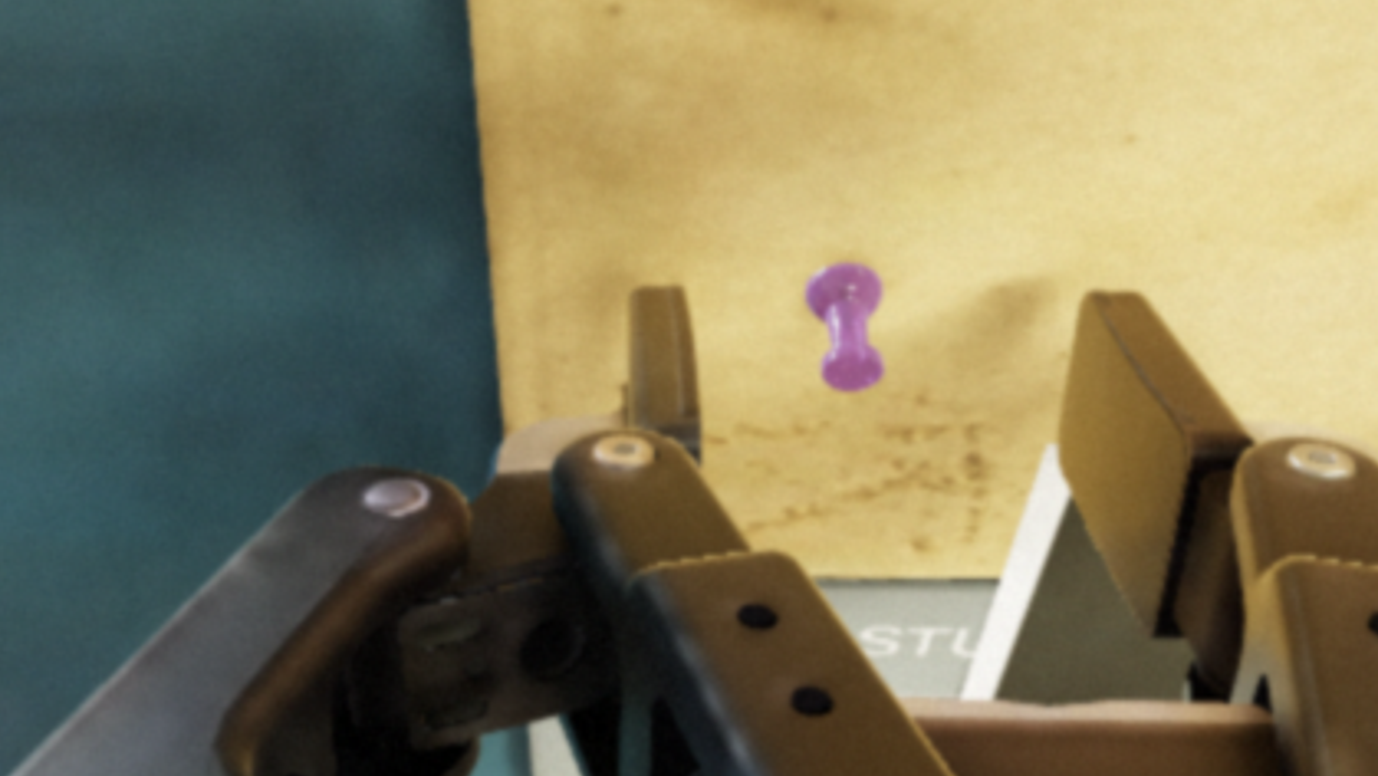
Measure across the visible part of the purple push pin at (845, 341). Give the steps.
Real size ≈ 1.5 cm
Edges: (842, 263), (847, 390)
Size in pixels = sqrt((847 - 842)^2 + (390 - 263)^2) = 127 px
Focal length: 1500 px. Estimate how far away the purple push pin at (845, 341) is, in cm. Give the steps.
Depth = focal length * real size / size in pixels = 1500 * 1.5 / 127 = 17.7 cm
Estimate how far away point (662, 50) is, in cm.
15.2
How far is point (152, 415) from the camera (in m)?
0.22
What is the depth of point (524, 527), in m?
0.12
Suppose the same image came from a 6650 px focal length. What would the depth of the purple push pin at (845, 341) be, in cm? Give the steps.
Depth = focal length * real size / size in pixels = 6650 * 1.5 / 127 = 78.5 cm
